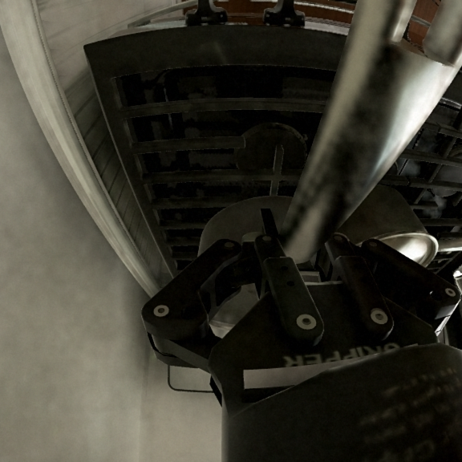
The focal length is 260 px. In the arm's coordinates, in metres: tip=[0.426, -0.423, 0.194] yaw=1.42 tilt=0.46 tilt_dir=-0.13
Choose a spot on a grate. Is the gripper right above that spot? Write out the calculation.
Grate: at (103, 58)
Spot straight below the gripper: (261, 92)
Error right in the picture ≈ -0.159 m
Error up in the picture ≈ 0.079 m
Picture right, in the arm's axes = (cos(yaw), sin(yaw)) = (cos(1.42), sin(1.42)) = (0.150, 0.989)
Picture up, in the arm's axes = (-sin(yaw), cos(yaw)) = (-0.989, 0.150)
Move = error right * picture right + error up * picture up = -0.159 * (0.150, 0.989) + 0.079 * (-0.989, 0.150) = (-0.102, -0.145) m
New position = tip + move = (0.426, -0.423) + (-0.102, -0.145) = (0.324, -0.568) m
Length of the move = sqrt((-0.102)^2 + (-0.145)^2) = 0.177 m
Lined up (within 0.02 m)? 0.177 >= 0.02, so no
